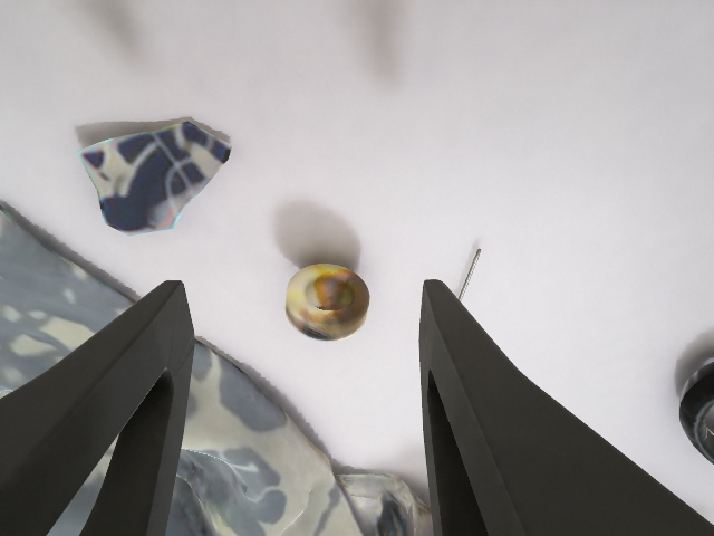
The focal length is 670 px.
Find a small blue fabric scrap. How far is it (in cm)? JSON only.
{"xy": [119, 170], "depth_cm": 13.1}
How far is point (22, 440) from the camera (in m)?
0.064
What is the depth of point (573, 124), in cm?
12.1
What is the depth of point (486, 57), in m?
0.113
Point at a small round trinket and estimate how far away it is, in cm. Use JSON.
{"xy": [317, 305], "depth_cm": 14.2}
